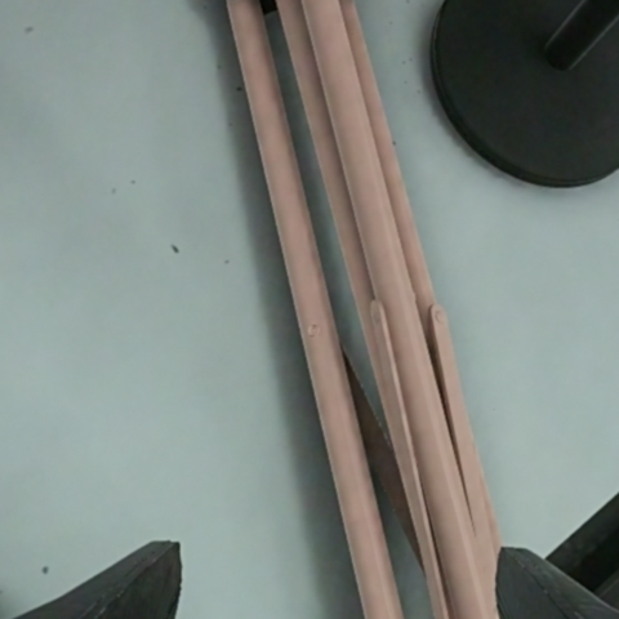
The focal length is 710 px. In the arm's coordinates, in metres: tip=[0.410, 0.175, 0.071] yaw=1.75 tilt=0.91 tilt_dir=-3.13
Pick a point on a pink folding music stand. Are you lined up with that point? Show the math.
Pink folding music stand: pixel (430, 453)
Spot straight below the gripper: (257, 515)
Gap right in the image: about 0.052 m
Gap up in the image: about 0.022 m
Image right, in the arm's axes = (cos(yaw), sin(yaw)) = (cos(1.75), sin(1.75)) = (-0.178, 0.984)
Image up, in the arm's axes = (-sin(yaw), cos(yaw)) = (-0.984, -0.178)
Move = gap right * image right + gap up * image up = 0.052 * (-0.178, 0.984) + 0.022 * (-0.984, -0.178) = (-0.031, 0.047) m
Goal = tip + move = (0.410, 0.175) + (-0.031, 0.047) = (0.379, 0.222) m
Length of the move = sqrt((-0.031)^2 + 0.047^2) = 0.056 m
Lined up (within 0.02 m)? 0.056 >= 0.02, so no
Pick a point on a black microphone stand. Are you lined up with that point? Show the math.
Black microphone stand: pixel (553, 45)
Spot straight below the gripper: (257, 515)
Gap right in the image: about 0.120 m
Gap up in the image: about 0.208 m
Image right, in the arm's axes = (cos(yaw), sin(yaw)) = (cos(1.75), sin(1.75)) = (-0.178, 0.984)
Image up, in the arm's axes = (-sin(yaw), cos(yaw)) = (-0.984, -0.178)
Move = gap right * image right + gap up * image up = 0.120 * (-0.178, 0.984) + 0.208 * (-0.984, -0.178) = (-0.226, 0.081) m
Goal = tip + move = (0.410, 0.175) + (-0.226, 0.081) = (0.184, 0.256) m
Length of the move = sqrt((-0.226)^2 + 0.081^2) = 0.240 m
Lined up (within 0.02 m)? 0.240 >= 0.02, so no
